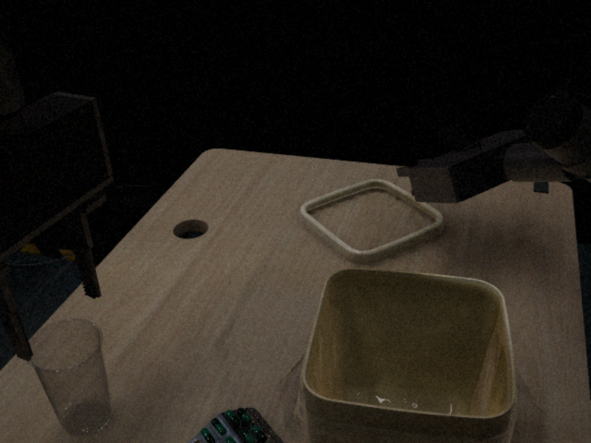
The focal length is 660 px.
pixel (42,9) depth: 1.78 metres
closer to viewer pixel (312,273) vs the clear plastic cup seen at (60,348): The clear plastic cup seen at (60,348)
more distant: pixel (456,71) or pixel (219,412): Pixel (456,71)
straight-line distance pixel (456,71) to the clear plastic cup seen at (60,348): 1.38 metres
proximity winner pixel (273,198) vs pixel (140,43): Pixel (273,198)
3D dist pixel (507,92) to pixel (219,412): 1.36 metres
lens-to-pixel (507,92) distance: 1.73 metres
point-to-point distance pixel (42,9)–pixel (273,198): 1.15 metres
